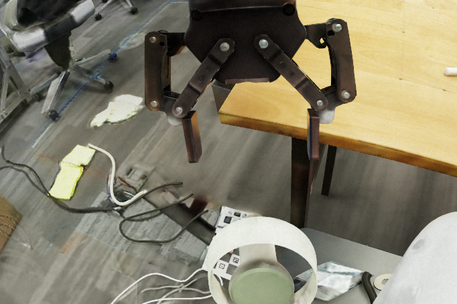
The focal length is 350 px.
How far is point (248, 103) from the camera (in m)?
0.45
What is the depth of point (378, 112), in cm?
41.2
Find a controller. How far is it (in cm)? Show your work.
Location: (273, 294)
Endpoints: (207, 269), (316, 269)
Apparent size = 316 - 207 = 109 px
True size ≈ 7.7 cm
Depth = focal length * true size / apparent size = 350 * 7.7 / 109 = 24.7 cm
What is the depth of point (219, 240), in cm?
24.3
